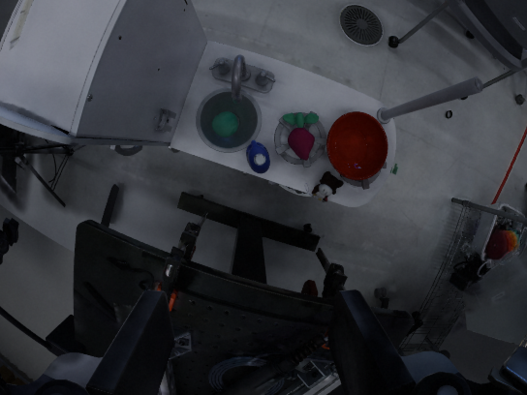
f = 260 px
point x=128, y=58 left or right of hand ... Left.
point x=118, y=264 left-right offset from the jaws ... Left 19.9 cm.
point x=117, y=109 sideways correction ... Left 19.2 cm.
